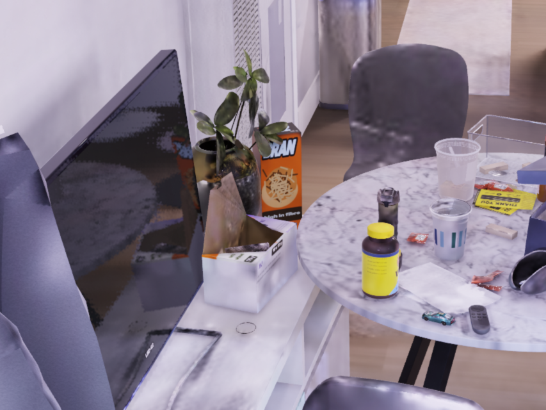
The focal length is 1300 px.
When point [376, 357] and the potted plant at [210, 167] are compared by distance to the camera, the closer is the potted plant at [210, 167].
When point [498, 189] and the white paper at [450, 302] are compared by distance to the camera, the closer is the white paper at [450, 302].
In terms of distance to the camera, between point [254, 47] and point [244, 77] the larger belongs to point [254, 47].
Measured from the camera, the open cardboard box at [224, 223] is 3.23 metres away.
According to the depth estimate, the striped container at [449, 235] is 3.02 metres from the camera.
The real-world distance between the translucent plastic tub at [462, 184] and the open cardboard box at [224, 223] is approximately 0.62 metres.
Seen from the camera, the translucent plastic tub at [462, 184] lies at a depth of 3.34 metres.
